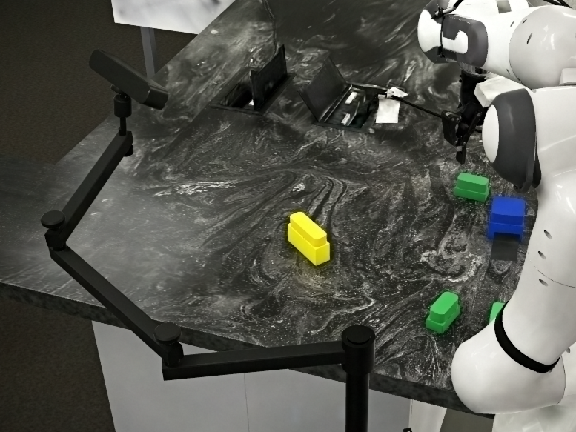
- camera to the green block at x=468, y=184 distance pls
Tell me briefly.
- Roughly 1.81 metres.
- Estimate how far from the lens the blue block at x=511, y=217 is. Tell me briefly.
- About 1.68 metres.
- Identify whichever of the outlet lid at x=325, y=86 and the yellow block at x=319, y=247 lies farther from the camera. Answer in a sentence.
- The outlet lid is the more distant one.
- Please report the distance between the lens and the spot at x=509, y=340. Tell me briefly.
- Depth: 1.13 metres.
- Are the camera and the spot at x=356, y=25 separated by more than 2 metres? Write 1 for yes and 0 for no.
- 1
- How far is the yellow block at x=319, y=247 to the green block at x=468, y=184? Tell me briefly.
- Straight line: 0.36 metres.
